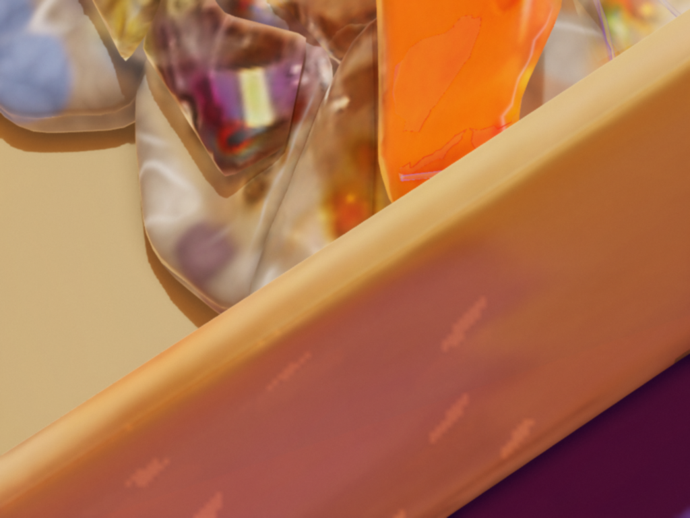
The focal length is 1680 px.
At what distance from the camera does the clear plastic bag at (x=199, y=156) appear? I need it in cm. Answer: 43.4
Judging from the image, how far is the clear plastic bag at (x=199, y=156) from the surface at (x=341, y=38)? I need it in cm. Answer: 4.8
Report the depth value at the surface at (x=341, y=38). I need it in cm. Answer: 42.7
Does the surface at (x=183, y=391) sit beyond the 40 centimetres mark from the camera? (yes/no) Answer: No
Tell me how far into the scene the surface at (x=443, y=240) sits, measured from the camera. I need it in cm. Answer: 25.5
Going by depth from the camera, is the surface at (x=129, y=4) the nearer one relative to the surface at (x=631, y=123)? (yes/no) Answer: No
